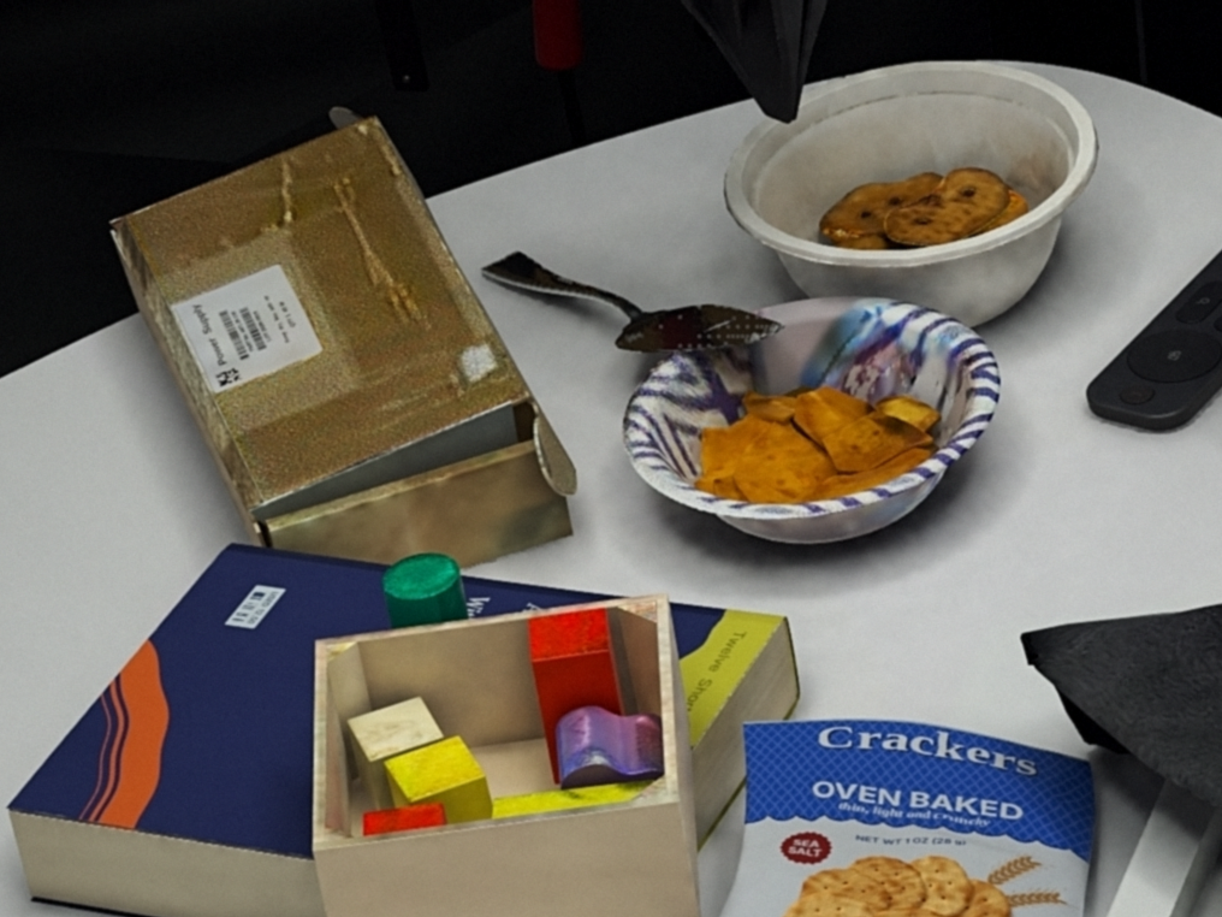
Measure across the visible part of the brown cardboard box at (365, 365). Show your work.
Actual size ≈ 12.5 cm
Edge pixels: (207, 446), (483, 306)
Size in the image = √((483 − 207)² + (446 − 306)²) = 309 px
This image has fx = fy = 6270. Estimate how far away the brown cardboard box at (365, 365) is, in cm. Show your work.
Depth = focal length × actual size / size in the image = 6270 × 12.5 / 309 = 253.6 cm
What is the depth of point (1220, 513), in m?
2.45
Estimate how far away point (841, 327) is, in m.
2.54
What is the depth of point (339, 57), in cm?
439.2
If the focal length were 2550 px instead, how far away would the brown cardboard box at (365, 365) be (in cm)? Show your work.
Depth = focal length × actual size / size in the image = 2550 × 12.5 / 309 = 103.2 cm
